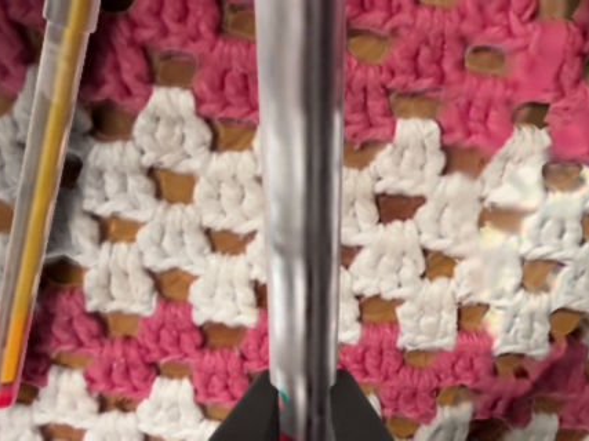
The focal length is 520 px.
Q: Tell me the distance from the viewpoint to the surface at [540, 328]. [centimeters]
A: The surface at [540, 328] sits about 15 centimeters away.
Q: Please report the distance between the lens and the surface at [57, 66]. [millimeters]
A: Estimated at 106 millimeters.
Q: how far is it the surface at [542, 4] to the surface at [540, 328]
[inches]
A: roughly 3 inches
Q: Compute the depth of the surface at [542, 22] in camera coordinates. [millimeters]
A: It's roughly 115 millimeters from the lens.
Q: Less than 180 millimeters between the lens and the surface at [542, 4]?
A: Yes.
